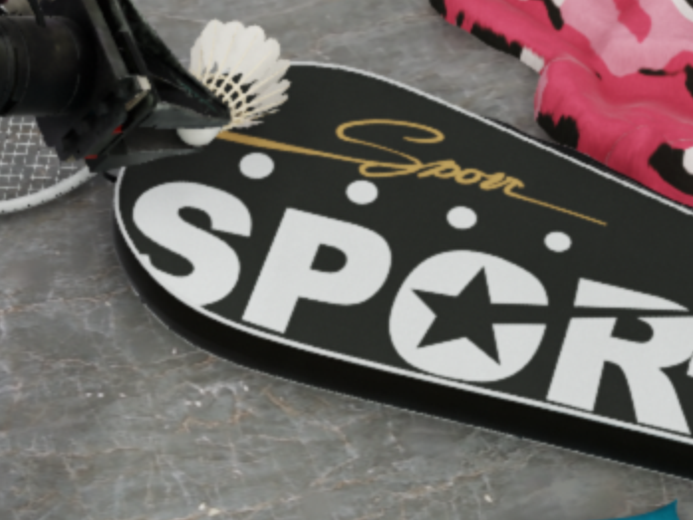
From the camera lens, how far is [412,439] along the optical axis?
3.878 ft

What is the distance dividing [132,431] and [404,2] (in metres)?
0.427

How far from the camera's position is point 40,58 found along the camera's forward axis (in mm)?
1055

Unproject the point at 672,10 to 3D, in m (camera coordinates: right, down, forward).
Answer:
(0.229, -0.175, 1.367)

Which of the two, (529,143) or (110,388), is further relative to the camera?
(529,143)

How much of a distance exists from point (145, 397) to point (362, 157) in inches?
8.55

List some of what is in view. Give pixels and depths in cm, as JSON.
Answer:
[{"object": "white shuttlecock", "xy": [247, 48], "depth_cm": 118.0}]

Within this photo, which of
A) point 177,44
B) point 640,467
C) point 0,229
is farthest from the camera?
point 177,44

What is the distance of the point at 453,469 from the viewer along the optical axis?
1.169m

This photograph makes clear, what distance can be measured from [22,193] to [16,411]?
7.15 inches

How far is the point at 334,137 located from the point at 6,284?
0.777 ft

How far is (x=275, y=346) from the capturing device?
3.853 feet

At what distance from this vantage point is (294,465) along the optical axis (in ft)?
3.830

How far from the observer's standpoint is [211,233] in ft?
4.011

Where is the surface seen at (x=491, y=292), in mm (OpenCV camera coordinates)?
(90, 20, 1201)

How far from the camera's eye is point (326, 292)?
3.922 ft

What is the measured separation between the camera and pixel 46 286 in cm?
125.1
